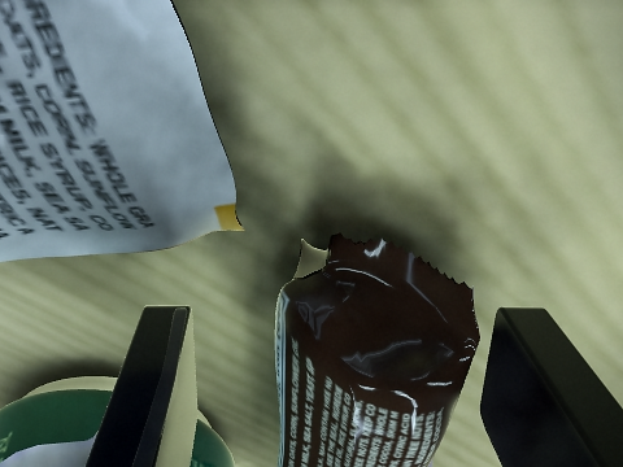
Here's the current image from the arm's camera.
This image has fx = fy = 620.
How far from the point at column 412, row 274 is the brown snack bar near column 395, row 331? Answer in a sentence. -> The segment joining the brown snack bar near column 395, row 331 and the point at column 412, row 274 has a length of 9 mm.
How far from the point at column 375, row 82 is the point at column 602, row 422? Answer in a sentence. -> The segment joining the point at column 602, row 422 and the point at column 375, row 82 has a length of 50 mm.
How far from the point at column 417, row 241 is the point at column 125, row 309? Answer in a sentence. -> The segment joining the point at column 125, row 309 and the point at column 417, row 241 has a length of 55 mm.
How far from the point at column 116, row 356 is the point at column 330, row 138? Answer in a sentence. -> The segment joining the point at column 330, row 138 and the point at column 116, row 356 has a length of 66 mm.
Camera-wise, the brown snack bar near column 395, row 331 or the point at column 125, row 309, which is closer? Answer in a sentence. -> Of the two, the brown snack bar near column 395, row 331 and the point at column 125, row 309, the one nearest the camera is the brown snack bar near column 395, row 331.
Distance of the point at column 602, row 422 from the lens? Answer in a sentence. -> The camera sees the point at column 602, row 422 at a depth of 71 mm.
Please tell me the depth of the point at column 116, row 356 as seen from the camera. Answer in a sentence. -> In this image, the depth of the point at column 116, row 356 is roughly 123 mm.
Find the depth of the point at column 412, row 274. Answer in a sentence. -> The camera depth at the point at column 412, row 274 is 91 mm.
